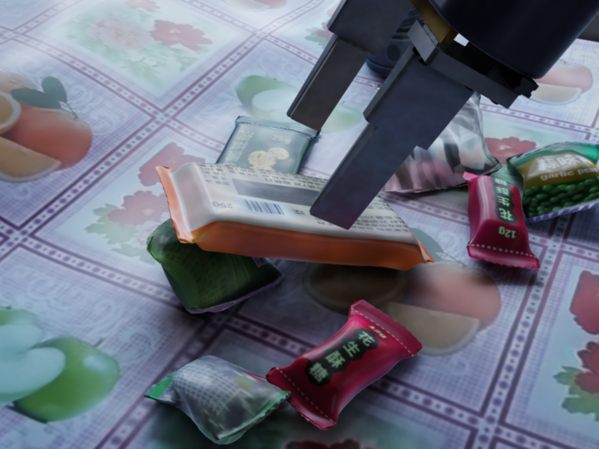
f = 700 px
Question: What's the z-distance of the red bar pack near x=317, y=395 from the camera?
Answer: The image puts the red bar pack near x=317, y=395 at a depth of 27.0 cm.

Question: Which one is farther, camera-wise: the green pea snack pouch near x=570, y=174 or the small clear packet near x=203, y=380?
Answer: As for the green pea snack pouch near x=570, y=174 and the small clear packet near x=203, y=380, the farther away is the green pea snack pouch.

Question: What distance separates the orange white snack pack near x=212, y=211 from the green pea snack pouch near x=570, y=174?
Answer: In the real scene, the orange white snack pack near x=212, y=211 and the green pea snack pouch near x=570, y=174 are separated by 19.8 cm, point to point.

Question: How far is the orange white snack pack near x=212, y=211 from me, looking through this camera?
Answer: In this image, the depth of the orange white snack pack near x=212, y=211 is roughly 30.3 cm.

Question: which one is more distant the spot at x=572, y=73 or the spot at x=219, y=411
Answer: Between the spot at x=572, y=73 and the spot at x=219, y=411, the more distant from the lens is the spot at x=572, y=73.

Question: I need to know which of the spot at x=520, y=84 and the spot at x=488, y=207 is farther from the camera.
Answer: From the camera's viewpoint, the farther of the spot at x=520, y=84 and the spot at x=488, y=207 is the spot at x=488, y=207.

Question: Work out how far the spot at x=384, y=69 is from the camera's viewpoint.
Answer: Measured from the camera, the spot at x=384, y=69 is 51.1 cm away.

